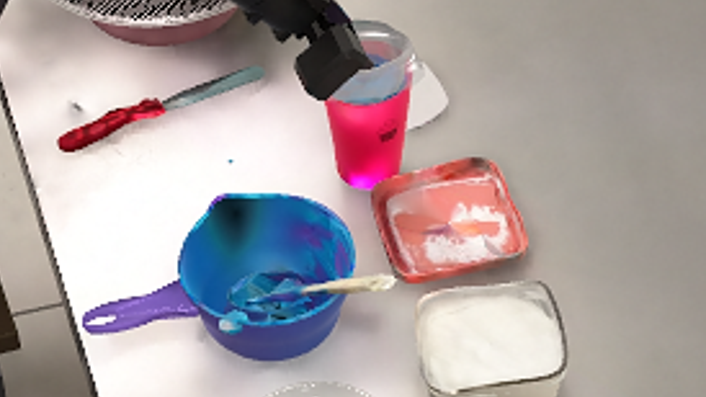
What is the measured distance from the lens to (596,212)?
3.661 metres

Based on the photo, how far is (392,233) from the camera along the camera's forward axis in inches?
143.61

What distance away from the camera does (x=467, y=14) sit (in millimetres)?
3846

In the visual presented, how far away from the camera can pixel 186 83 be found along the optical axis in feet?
12.442

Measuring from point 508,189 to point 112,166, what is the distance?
0.383 meters

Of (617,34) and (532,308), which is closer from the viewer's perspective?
(532,308)

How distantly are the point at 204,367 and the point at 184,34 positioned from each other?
424 millimetres

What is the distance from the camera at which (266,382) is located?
3.531 m

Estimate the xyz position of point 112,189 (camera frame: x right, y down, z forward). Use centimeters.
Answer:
(-23.1, -0.9, 369.9)

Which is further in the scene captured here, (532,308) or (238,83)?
(238,83)

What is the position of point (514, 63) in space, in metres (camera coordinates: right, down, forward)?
(0.158, -0.133, 3.798)

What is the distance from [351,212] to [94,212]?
0.807 feet

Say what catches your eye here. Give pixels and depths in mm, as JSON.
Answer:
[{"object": "purple mixing bowl", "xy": [238, 253], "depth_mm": 3606}, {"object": "spatula", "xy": [295, 292], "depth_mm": 3519}]

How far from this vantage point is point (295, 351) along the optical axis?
138.74 inches

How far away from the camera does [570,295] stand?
3592 millimetres

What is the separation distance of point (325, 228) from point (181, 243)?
15.8 centimetres

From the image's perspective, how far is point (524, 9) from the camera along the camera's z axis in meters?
3.848
